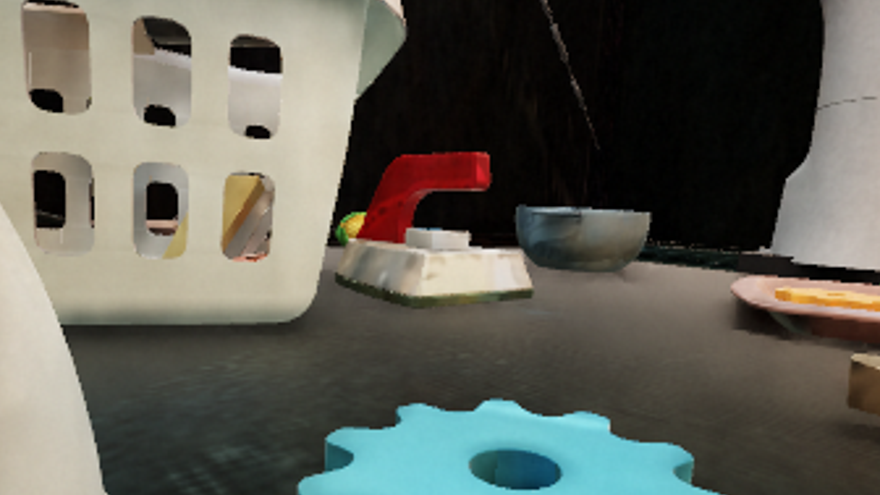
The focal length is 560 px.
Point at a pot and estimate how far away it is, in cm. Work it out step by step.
Location: (627, 237)
Opposite edges: (518, 239), (646, 239)
Size in pixels = 646 − 518 = 128 px
Real size ≈ 10.5 cm
Distance from the camera = focal length × real size / size in pixels = 560 × 10.5 / 128 = 45.9 cm
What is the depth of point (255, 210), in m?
0.281
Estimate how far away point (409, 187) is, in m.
0.305
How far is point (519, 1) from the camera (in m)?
0.758
